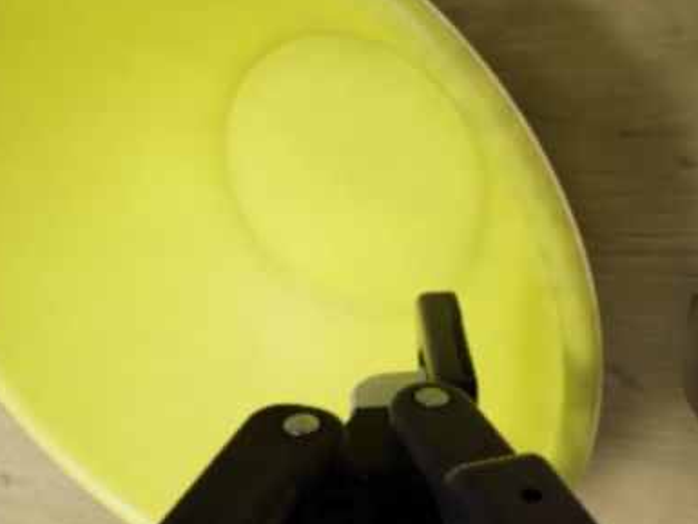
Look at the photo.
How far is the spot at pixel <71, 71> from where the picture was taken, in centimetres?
22.1 centimetres
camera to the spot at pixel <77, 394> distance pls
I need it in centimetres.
24.5 centimetres
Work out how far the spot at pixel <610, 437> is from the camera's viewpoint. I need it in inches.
9.6 inches
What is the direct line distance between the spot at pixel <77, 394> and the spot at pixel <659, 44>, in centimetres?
17.2 centimetres
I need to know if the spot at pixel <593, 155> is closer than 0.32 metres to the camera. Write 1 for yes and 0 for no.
1
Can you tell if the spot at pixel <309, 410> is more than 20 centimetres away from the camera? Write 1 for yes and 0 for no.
0
